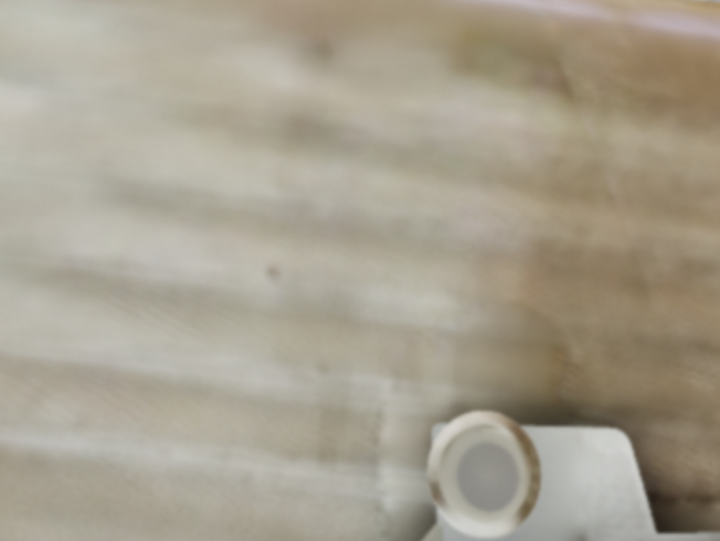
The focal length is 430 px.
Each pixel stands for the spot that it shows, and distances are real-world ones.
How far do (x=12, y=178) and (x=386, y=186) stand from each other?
0.329 ft

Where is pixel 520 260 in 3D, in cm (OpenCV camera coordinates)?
(4.5, -0.3, 11.2)

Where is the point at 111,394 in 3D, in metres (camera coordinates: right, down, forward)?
(-0.060, 0.031, 0.130)

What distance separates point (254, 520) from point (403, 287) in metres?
0.068

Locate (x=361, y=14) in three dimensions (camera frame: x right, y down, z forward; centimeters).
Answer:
(0.2, -7.2, 12.0)

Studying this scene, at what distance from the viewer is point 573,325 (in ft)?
0.348

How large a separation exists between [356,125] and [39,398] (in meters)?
0.106

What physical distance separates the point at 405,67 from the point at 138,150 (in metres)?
0.075

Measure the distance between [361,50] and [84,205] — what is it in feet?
0.280

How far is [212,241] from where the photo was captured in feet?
0.411

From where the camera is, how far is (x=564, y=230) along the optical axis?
107 millimetres

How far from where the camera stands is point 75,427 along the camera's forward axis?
0.128 metres

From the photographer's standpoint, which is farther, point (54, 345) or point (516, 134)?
point (54, 345)

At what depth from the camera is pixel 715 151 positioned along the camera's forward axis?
0.101 m

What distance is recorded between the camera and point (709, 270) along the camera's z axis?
101 millimetres

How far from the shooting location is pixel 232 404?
0.409ft

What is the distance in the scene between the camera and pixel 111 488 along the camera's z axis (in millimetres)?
128

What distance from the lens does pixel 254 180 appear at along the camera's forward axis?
12.2 centimetres

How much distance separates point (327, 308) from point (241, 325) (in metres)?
0.023
